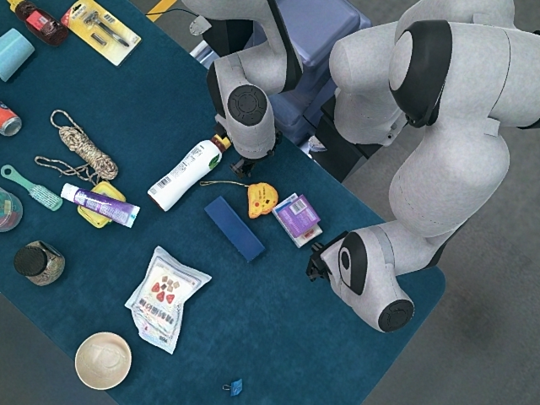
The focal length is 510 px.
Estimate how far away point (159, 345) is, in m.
1.127
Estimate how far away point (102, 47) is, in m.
1.261
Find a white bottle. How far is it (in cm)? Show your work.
Location: (170, 187)
Endpoints: (156, 202), (220, 141)
Apparent size = √((220 - 156)² + (202 - 141)²) = 88 px
Physical size ≈ 20.2 cm
Depth = focal length × physical size / apparent size = 510 × 20.2 / 88 = 117.1 cm
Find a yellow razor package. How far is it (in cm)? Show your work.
Location: (118, 40)
Endpoints: (71, 5), (130, 54)
Apparent size = √((130 - 71)² + (54 - 5)²) = 77 px
Physical size ≈ 19.7 cm
Depth = focal length × physical size / apparent size = 510 × 19.7 / 77 = 130.5 cm
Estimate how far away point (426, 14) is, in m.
0.663
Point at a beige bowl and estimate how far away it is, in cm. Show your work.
Location: (110, 364)
Endpoints: (84, 341), (123, 380)
Apparent size = √((123 - 84)² + (380 - 341)²) = 55 px
Physical size ≈ 11.8 cm
Depth = focal length × physical size / apparent size = 510 × 11.8 / 55 = 109.4 cm
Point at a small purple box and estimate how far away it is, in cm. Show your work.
Location: (294, 214)
Endpoints: (285, 226), (312, 207)
Apparent size = √((312 - 285)² + (226 - 207)²) = 33 px
Physical size ≈ 7.1 cm
Depth = focal length × physical size / apparent size = 510 × 7.1 / 33 = 109.7 cm
